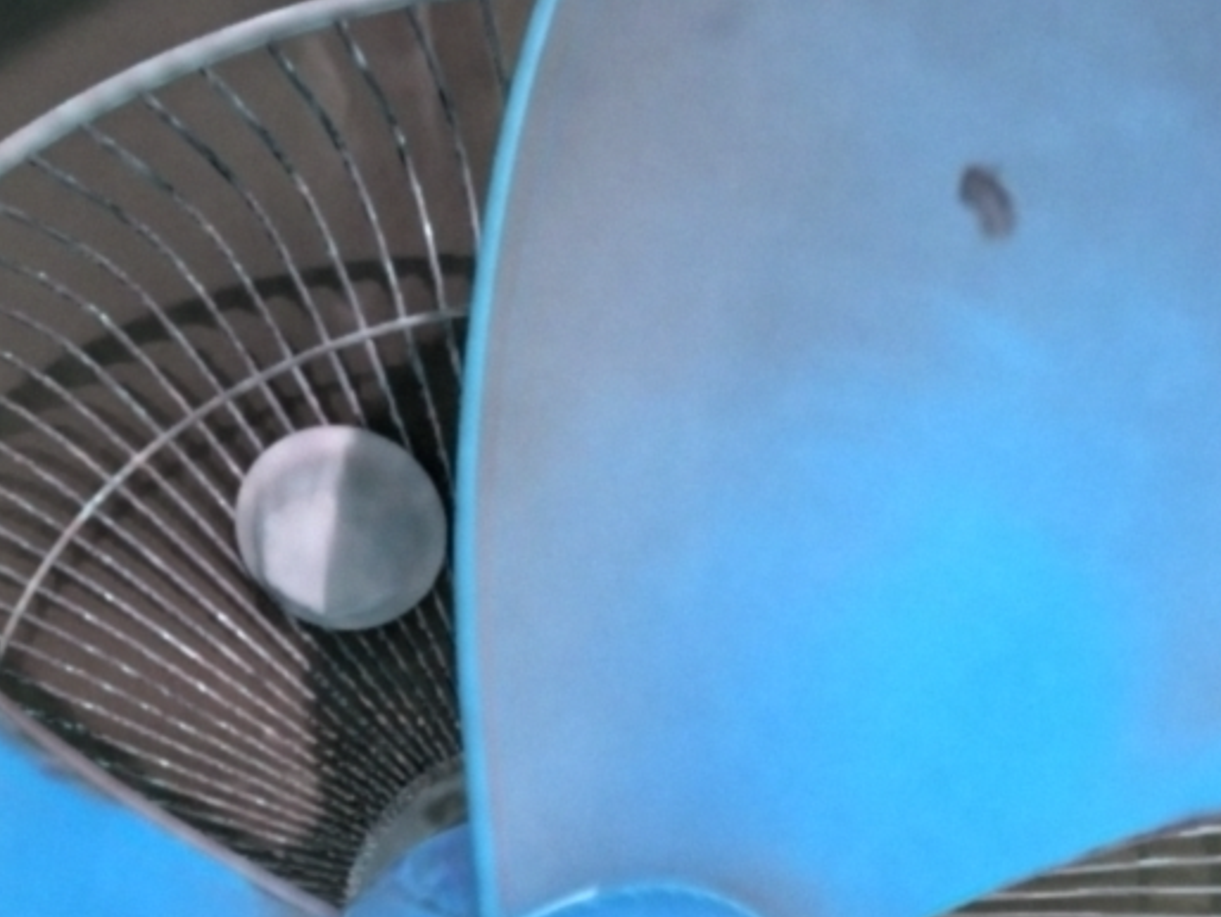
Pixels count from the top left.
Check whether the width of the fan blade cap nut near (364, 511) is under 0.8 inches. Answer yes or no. No.
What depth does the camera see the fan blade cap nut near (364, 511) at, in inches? 6.3 inches.
